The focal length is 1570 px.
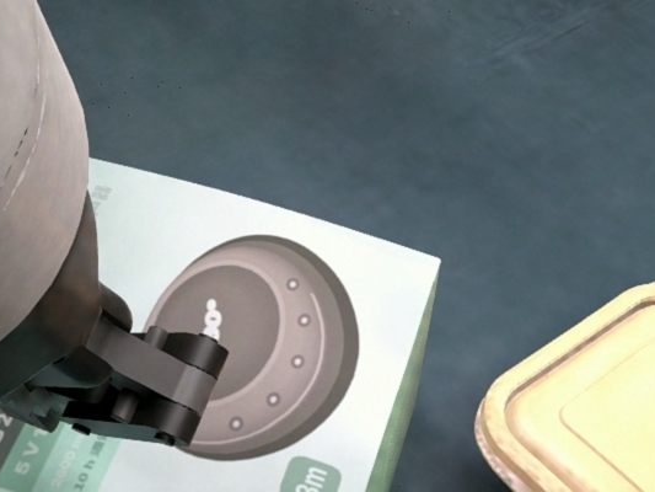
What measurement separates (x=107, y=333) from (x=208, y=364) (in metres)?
0.026

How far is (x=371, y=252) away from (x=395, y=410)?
0.063m

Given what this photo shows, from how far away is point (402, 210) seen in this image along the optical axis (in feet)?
2.379

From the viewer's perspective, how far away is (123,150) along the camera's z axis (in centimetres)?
73.2

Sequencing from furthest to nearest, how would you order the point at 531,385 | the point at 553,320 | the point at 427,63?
the point at 427,63, the point at 553,320, the point at 531,385

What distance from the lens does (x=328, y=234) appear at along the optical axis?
0.577 meters

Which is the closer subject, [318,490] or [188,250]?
[318,490]

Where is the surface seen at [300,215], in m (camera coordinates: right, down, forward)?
(-0.010, -0.011, 0.581)

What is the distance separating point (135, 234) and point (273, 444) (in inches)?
4.00

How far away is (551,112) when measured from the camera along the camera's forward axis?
78.3 centimetres

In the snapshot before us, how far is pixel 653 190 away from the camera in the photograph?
753 millimetres

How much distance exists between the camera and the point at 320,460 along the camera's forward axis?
51.0 cm

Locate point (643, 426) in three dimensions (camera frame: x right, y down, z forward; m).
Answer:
(0.116, 0.066, 0.577)

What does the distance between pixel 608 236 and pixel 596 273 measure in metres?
0.025

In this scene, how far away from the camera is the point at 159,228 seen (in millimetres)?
569

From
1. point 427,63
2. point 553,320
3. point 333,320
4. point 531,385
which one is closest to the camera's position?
point 333,320

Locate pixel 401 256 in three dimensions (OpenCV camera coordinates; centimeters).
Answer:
(2.7, 0.4, 57.6)

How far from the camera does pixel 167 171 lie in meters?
0.726

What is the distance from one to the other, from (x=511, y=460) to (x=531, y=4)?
0.346m

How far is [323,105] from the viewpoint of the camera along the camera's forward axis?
76.9 cm

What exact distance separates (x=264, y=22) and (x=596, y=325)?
277 millimetres

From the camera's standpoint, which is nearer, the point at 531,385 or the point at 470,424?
the point at 531,385

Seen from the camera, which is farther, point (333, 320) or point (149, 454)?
point (333, 320)
